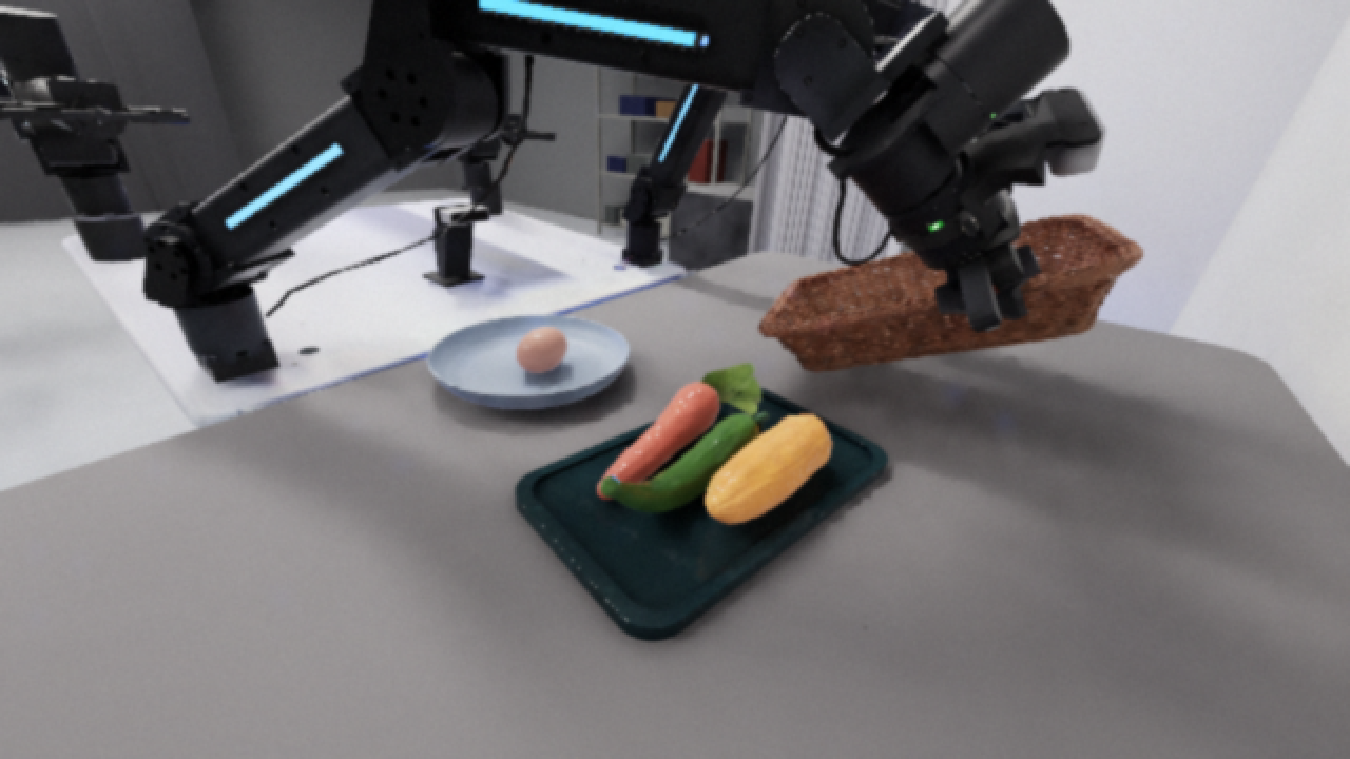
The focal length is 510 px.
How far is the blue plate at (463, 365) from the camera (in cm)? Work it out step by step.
Physical size ~ 19.4 cm
Opposite edges: (426, 361), (626, 361)
Apparent size = 626 - 426 = 200 px
Depth = focal length * physical size / apparent size = 510 * 19.4 / 200 = 49.5 cm
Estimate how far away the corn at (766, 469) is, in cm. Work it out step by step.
Physical size ~ 4.3 cm
Opposite edges: (746, 445), (788, 495)
Apparent size = sqrt((788 - 746)**2 + (495 - 445)**2) = 65 px
Depth = focal length * physical size / apparent size = 510 * 4.3 / 65 = 33.7 cm
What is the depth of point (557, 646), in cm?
26.2
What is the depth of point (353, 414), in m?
0.444
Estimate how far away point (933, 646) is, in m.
0.274
